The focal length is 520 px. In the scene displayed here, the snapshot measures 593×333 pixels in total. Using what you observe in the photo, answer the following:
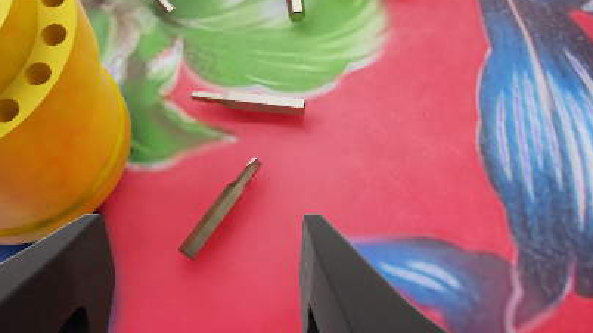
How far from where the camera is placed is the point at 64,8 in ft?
0.28

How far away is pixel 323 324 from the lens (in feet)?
0.20

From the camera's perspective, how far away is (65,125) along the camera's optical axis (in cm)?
8.7

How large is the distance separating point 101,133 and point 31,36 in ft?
0.09

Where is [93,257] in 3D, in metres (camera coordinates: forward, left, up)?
(0.075, 0.030, -0.014)

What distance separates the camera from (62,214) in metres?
0.10

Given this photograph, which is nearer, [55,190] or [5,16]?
[5,16]

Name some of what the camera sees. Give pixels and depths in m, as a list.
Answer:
- small metal rod (229, 192): 0.113 m

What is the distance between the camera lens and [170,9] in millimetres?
134

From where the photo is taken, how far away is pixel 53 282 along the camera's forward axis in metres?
0.06

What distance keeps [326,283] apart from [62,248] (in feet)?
0.11

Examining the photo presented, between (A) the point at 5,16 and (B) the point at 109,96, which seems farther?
(B) the point at 109,96

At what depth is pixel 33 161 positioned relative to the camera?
0.277 ft

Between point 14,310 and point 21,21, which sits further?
point 21,21

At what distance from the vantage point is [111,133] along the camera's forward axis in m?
0.11

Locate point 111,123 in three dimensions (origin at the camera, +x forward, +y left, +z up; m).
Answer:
(0.108, 0.039, 0.009)

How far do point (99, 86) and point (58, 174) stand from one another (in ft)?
0.06
